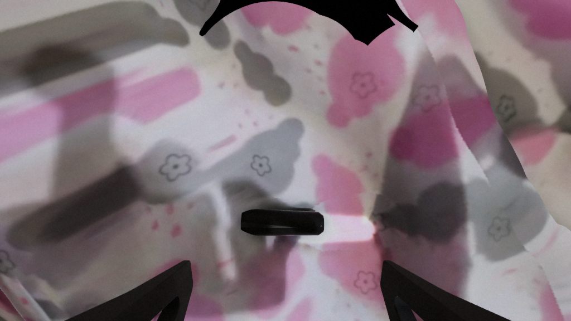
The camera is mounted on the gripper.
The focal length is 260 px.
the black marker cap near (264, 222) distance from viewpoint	0.158 metres.
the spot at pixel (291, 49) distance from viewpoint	0.150 metres.
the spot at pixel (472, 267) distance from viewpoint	0.150 metres.
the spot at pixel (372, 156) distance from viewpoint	0.167 metres.
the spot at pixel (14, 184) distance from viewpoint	0.124 metres.
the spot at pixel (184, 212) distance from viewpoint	0.150 metres.
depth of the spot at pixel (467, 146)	0.143 metres.
